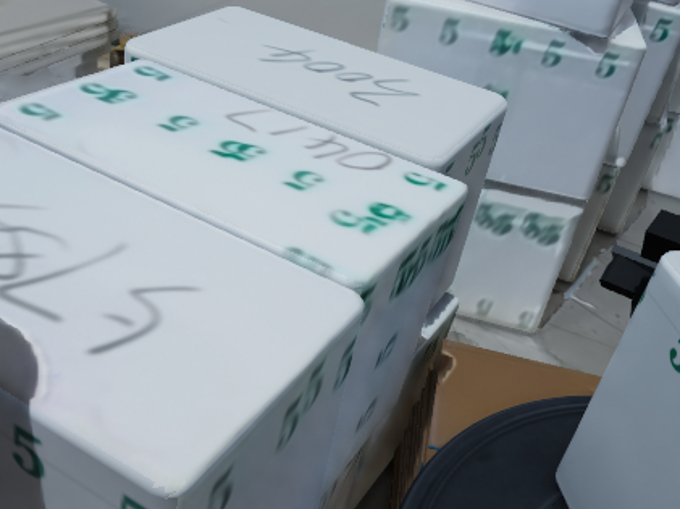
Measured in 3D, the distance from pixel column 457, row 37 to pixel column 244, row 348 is 21.5 inches.
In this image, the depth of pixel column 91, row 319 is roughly 12.1 inches.
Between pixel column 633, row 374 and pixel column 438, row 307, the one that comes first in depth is pixel column 633, row 374.
